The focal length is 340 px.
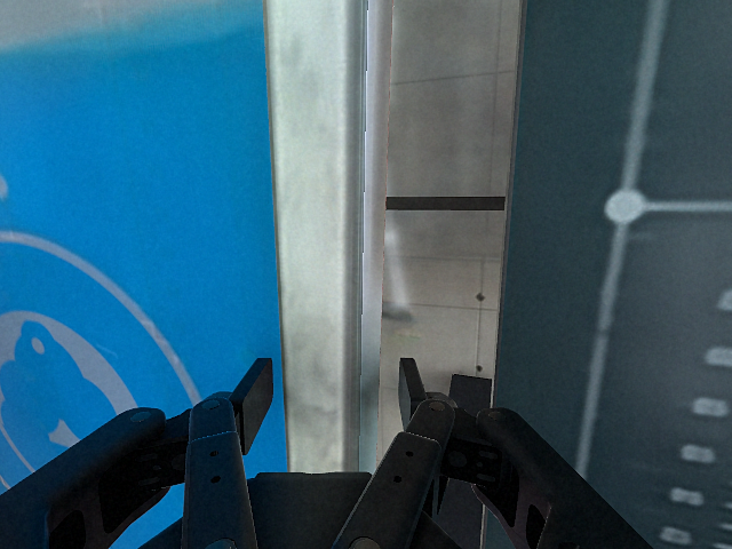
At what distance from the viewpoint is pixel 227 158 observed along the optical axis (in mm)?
152

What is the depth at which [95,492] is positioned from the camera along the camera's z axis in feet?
0.291

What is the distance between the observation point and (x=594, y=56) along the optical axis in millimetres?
104

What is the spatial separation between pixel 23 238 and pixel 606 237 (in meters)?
0.300

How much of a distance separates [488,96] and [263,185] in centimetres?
85.1

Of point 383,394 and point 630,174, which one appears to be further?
point 383,394

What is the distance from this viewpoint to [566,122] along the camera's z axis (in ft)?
0.363

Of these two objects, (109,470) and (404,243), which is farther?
(404,243)

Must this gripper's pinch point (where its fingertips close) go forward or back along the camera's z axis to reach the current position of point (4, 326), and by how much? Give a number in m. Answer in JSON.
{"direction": "forward", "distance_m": 0.079}

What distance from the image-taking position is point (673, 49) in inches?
3.84

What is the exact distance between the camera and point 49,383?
24.3 cm

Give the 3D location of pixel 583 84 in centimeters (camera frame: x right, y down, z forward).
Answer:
(6.9, -6.0, 10.7)

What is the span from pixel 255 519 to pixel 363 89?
4.46 inches

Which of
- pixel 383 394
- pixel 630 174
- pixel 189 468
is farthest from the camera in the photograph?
pixel 383 394

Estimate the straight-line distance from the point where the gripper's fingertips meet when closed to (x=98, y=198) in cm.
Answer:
15.2

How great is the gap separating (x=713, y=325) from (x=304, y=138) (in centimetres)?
14.9

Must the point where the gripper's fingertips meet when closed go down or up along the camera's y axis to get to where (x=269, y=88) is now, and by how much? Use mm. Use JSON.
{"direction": "up", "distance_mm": 106}

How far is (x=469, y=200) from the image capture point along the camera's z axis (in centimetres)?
81.5

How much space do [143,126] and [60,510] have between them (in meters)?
0.150

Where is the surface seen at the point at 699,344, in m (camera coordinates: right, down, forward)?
(0.115, 0.024, 0.114)

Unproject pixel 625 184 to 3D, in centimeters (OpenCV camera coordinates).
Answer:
(8.5, -2.9, 11.0)

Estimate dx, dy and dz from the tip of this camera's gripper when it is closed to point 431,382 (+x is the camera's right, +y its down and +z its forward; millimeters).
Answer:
(223, 292, 908)

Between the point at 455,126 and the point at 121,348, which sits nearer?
the point at 121,348

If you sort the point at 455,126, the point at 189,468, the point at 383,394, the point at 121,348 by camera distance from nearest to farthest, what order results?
the point at 189,468 → the point at 121,348 → the point at 455,126 → the point at 383,394

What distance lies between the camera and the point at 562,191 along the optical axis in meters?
0.116

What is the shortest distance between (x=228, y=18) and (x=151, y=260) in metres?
0.118

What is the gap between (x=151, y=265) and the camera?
0.184 meters
